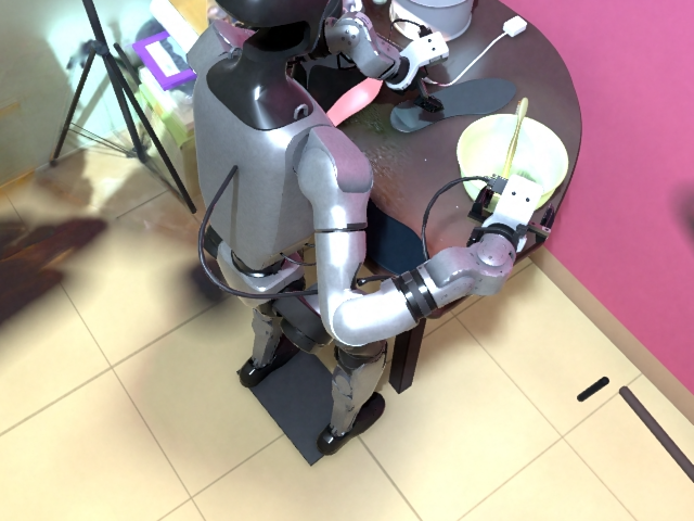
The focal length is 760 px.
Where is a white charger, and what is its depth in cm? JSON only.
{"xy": [517, 25], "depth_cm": 154.2}
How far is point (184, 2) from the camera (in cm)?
202.8
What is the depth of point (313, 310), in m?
1.273
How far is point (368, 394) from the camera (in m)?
1.688
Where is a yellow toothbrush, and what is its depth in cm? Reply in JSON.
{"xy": [512, 149], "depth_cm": 132.3}
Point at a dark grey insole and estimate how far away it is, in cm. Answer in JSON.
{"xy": [478, 102], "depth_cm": 145.6}
